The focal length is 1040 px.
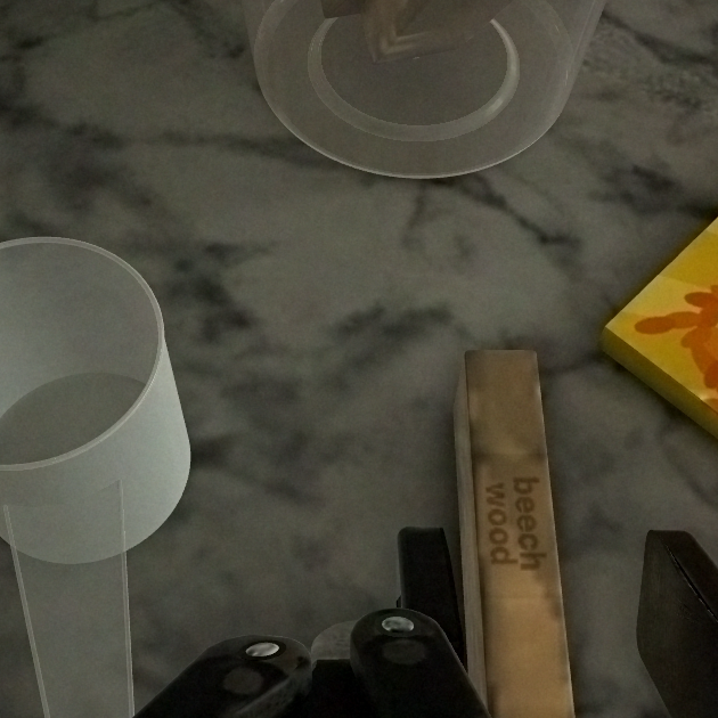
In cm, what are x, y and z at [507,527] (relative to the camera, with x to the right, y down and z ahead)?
(2.7, 3.0, 18.6)

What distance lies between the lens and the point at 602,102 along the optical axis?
276 mm

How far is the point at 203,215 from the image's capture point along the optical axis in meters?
0.254

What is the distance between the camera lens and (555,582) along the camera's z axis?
0.181 m

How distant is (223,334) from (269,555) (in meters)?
0.054

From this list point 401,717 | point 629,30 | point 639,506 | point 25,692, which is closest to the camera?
point 401,717

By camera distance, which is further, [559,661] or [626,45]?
[626,45]

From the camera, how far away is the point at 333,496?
0.710 feet

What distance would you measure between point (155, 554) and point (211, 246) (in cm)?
7.8

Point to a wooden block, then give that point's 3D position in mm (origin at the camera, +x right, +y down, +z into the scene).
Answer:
(489,503), at (24, 26, 189)

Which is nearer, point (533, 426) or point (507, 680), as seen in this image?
point (507, 680)

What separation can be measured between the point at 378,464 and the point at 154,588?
0.173 feet

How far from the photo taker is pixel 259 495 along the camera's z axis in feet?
0.709

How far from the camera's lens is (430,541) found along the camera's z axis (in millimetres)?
156

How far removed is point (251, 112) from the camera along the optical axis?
272mm

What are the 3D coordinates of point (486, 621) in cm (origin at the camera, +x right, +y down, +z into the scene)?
(2.2, 4.5, 17.7)

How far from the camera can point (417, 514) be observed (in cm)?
21.5

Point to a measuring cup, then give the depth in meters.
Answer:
(81,429), 0.222 meters

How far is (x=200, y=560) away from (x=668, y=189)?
14.7 centimetres
